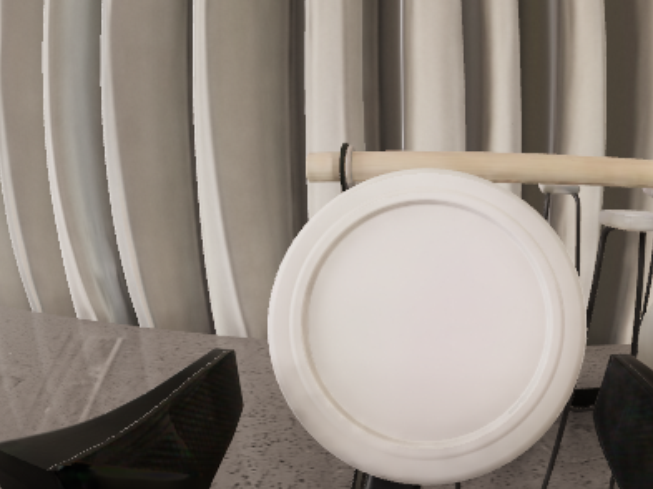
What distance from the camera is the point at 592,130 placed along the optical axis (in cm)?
29.6

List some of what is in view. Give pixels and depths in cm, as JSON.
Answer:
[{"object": "cup rack", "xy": [338, 170], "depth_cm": 19.2}, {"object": "white mug", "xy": [404, 370], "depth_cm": 10.8}]

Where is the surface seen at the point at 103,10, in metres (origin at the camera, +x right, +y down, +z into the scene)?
(-0.224, -0.217, 0.362)

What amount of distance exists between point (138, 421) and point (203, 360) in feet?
0.107

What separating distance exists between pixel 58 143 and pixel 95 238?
113mm

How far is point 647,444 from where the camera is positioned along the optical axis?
0.237 feet

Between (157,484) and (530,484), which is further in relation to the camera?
(530,484)

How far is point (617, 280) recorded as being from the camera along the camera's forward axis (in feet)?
1.173

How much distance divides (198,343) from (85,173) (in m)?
0.222

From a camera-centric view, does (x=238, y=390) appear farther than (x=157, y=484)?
Yes

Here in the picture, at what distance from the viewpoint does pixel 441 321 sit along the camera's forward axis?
0.109m

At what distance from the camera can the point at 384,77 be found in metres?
0.410

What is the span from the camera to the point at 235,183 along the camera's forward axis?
1.261ft

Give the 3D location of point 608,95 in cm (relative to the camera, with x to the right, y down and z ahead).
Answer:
(25.7, -14.1, 34.5)

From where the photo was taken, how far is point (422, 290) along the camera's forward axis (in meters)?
0.113

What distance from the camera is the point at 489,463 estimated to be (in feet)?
0.317

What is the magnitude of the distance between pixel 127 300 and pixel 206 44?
323 mm
